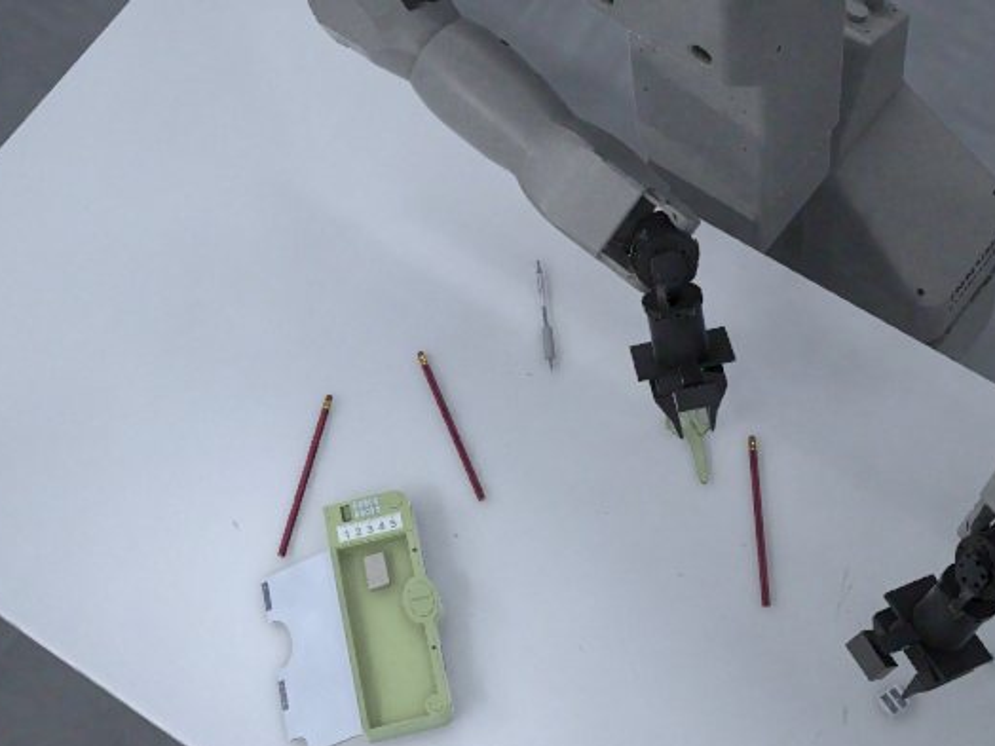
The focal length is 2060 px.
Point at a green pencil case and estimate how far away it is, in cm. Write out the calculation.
Pixel: (378, 642)
Opposite edges: (336, 503), (376, 741)
Apparent size = sqrt((376 - 336)**2 + (741 - 503)**2) = 241 px
True size ~ 25.9 cm
Depth = focal length * true size / apparent size = 2060 * 25.9 / 241 = 221.4 cm
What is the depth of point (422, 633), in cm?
212.5
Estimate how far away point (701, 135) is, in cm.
228.3
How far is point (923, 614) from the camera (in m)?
1.94
